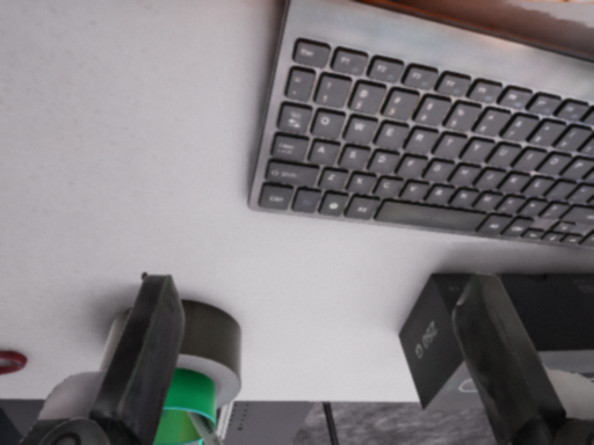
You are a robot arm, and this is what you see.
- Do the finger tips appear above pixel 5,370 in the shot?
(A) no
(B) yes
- (B)
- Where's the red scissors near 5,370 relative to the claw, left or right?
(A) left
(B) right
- (A)
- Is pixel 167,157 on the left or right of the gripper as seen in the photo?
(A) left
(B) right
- (A)
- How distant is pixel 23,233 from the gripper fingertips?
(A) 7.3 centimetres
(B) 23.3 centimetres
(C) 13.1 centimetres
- (B)
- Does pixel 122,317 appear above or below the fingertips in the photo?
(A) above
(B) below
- (B)
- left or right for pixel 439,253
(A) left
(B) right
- (B)
